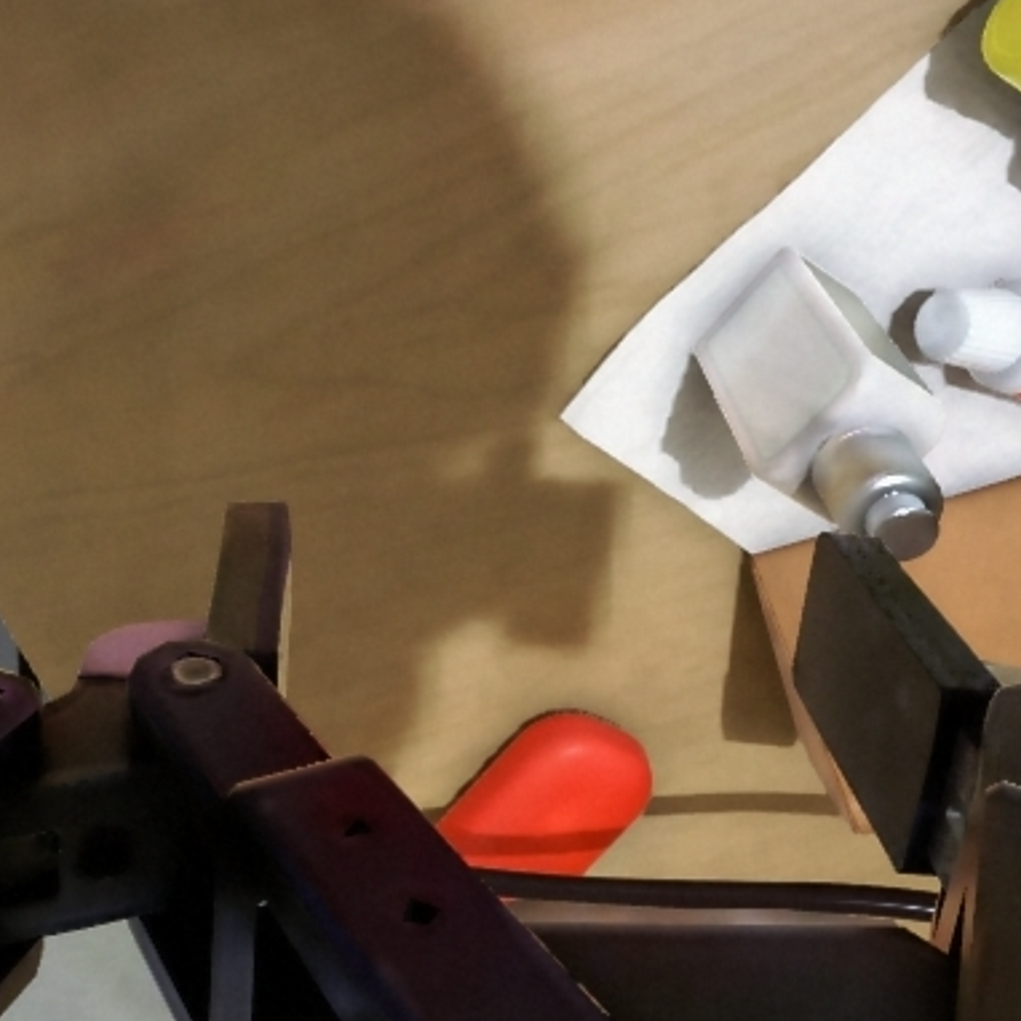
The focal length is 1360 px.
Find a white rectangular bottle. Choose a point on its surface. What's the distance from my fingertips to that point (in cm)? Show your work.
Where the fingertips would meet: at (536, 568), depth ≈ 17.3 cm
White rectangular bottle: at (813, 346), depth ≈ 26.2 cm
Forward = object depth - fingertip depth = 26.2 - 17.3 = 8.9 cm
Right of the fingertips ≈ 6.5 cm
Down from the fingertips ≈ -3.1 cm
Straight-line distance = √(forward² + right² + down²) = √(8.9² + 6.5² + (-3.1)²) = 11.4 cm
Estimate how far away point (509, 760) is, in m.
0.357
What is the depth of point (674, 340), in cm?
30.1
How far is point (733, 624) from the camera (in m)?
0.348
